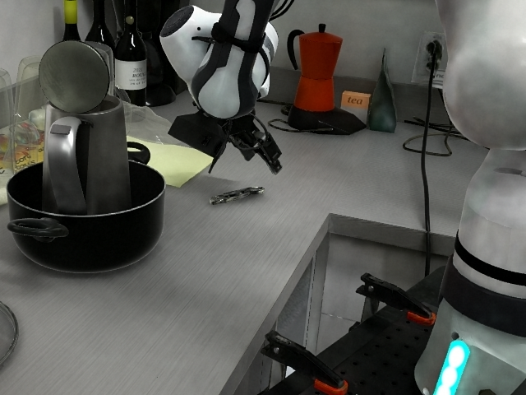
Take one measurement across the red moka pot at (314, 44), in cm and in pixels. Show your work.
Actual size ≈ 18.3 cm
Edge pixels: (306, 110), (316, 32)
Size in pixels = √((316 - 306)² + (110 - 32)²) = 79 px
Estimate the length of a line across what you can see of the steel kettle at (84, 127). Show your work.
Actual size ≈ 11.9 cm
Edge pixels: (44, 128), (125, 126)
Size in pixels = √((125 - 44)² + (128 - 126)²) = 81 px
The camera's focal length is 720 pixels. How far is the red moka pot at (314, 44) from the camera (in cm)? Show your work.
Depth = focal length · actual size / size in pixels = 720 · 18.3 / 79 = 166.8 cm
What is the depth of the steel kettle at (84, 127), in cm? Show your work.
Depth = focal length · actual size / size in pixels = 720 · 11.9 / 81 = 105.8 cm
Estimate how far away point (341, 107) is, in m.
1.809
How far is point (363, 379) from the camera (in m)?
0.804
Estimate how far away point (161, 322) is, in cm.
95.4
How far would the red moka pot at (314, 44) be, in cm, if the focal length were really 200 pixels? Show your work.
Depth = focal length · actual size / size in pixels = 200 · 18.3 / 79 = 46.3 cm
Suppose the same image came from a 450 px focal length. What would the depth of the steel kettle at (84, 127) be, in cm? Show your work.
Depth = focal length · actual size / size in pixels = 450 · 11.9 / 81 = 66.1 cm
